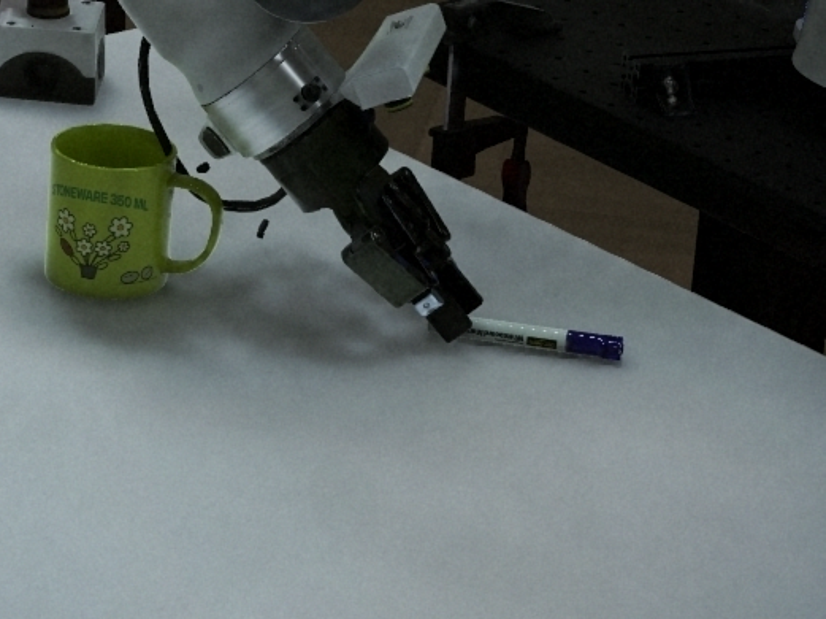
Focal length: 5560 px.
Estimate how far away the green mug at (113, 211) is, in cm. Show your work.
True size ≈ 11.9 cm
Opposite edges: (47, 208), (223, 217)
Apparent size = √((223 - 47)² + (217 - 208)²) = 176 px
Depth = focal length × true size / apparent size = 5560 × 11.9 / 176 = 375.9 cm
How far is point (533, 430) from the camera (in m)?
3.60
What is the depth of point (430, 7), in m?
3.71
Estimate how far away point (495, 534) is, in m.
3.46
